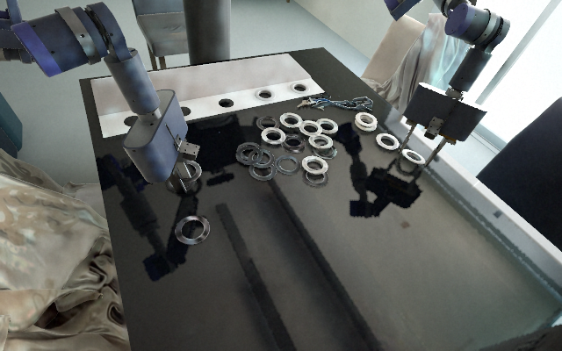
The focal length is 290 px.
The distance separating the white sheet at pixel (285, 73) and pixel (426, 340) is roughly 843 millimeters.
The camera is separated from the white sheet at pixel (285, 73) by 995 millimeters.
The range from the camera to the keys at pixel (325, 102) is 925 millimeters.
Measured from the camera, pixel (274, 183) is 680 millimeters away.
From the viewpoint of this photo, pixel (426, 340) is 495 millimeters away.
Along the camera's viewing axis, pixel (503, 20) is 568 millimeters out.
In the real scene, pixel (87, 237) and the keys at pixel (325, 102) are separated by 768 millimeters, point to point.
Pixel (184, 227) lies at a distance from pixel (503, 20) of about 752 millimeters.
